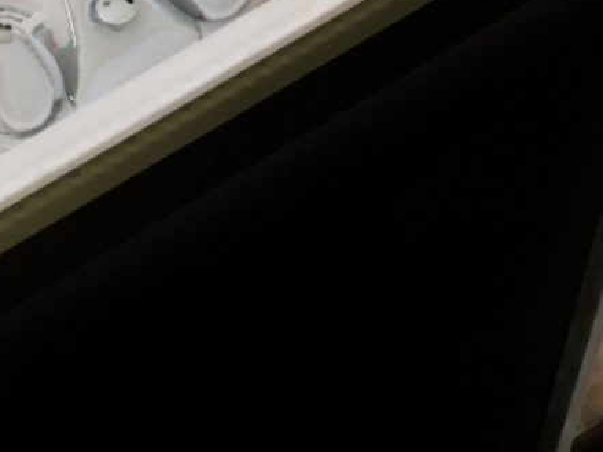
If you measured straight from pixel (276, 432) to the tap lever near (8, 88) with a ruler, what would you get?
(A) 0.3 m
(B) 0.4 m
B

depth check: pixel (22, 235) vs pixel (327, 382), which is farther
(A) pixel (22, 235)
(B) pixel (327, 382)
B

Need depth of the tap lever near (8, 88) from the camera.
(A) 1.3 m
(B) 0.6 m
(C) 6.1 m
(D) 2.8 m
A

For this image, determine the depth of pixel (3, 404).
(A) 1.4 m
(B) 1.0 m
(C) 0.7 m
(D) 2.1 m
A

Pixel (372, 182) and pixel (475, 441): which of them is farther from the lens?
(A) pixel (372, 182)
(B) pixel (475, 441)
B

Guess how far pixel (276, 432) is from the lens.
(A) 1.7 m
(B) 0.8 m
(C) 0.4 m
A

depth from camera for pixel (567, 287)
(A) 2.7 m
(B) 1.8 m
B

